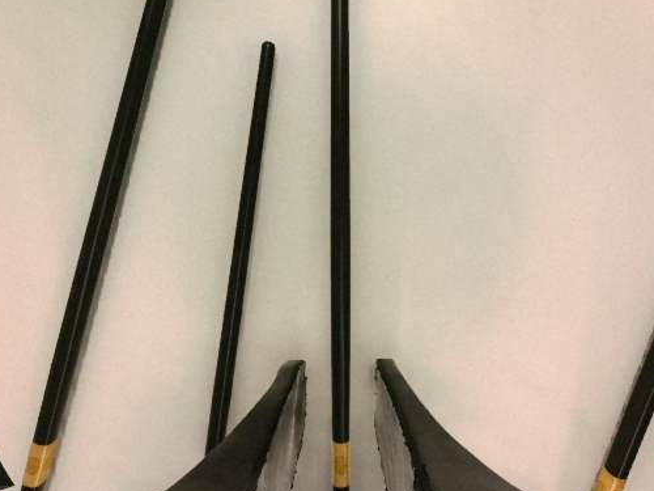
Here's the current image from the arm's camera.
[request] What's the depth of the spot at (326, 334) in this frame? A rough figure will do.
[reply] 13 centimetres.
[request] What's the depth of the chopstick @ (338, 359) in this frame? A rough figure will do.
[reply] 13 centimetres.
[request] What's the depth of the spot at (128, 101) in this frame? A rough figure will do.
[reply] 11 centimetres.
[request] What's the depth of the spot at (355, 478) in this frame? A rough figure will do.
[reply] 15 centimetres.
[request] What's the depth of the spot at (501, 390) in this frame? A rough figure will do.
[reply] 14 centimetres.
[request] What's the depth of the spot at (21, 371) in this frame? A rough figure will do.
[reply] 14 centimetres.
